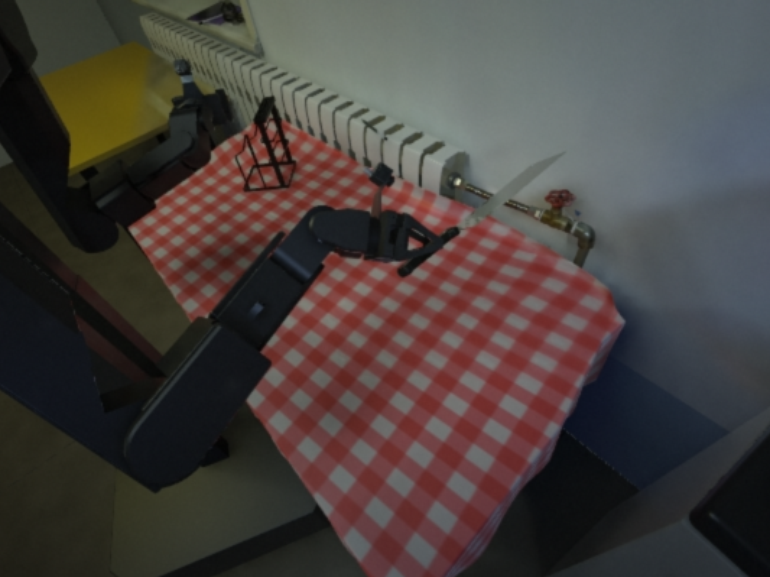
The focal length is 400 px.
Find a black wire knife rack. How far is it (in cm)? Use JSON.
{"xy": [262, 119], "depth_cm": 98.5}
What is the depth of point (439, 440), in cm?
64.5
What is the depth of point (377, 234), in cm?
55.9
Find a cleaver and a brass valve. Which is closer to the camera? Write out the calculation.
Cleaver: pixel (499, 201), depth: about 59.1 cm
Brass valve: pixel (582, 252), depth: about 80.1 cm
Compare the depths: 59.1 < 80.1
Answer: cleaver
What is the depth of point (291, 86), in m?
1.283
